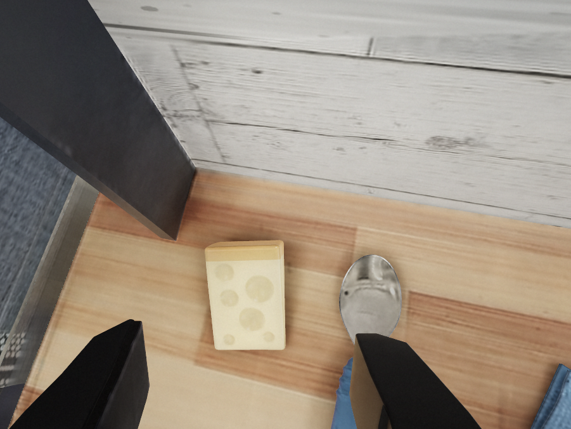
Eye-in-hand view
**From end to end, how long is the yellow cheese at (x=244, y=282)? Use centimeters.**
5.6 centimeters

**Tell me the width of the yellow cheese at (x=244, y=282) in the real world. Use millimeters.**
37 millimeters

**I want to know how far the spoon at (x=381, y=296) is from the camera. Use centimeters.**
20.2 centimeters

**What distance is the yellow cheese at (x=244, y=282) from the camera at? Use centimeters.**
19.1 centimeters

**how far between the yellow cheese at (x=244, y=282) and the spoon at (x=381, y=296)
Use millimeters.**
72 millimeters

